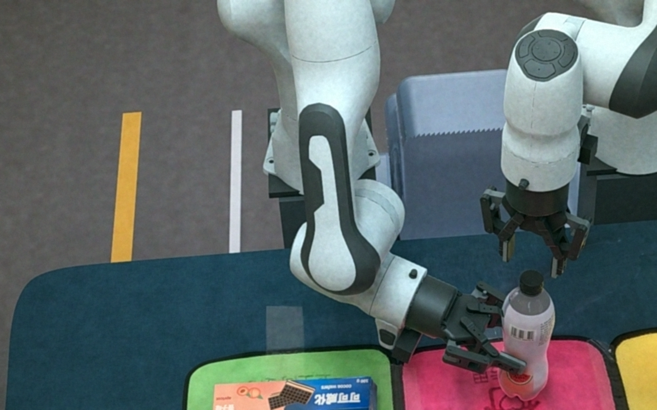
Input: Which is at a greater distance from the camera, the spot at (256, 15) or the spot at (311, 160)?
Output: spot at (256, 15)
Input: Estimate the distance from the camera to the spot at (435, 98). [m] Digits only.
Output: 2.54
Input: Please tell me the depth of the spot at (431, 85) as seen from the camera. [m] Digits only.
Output: 2.57
Input: How far is it from the spot at (493, 231) over to the spot at (583, 22), in m? Digits only.
Output: 0.29
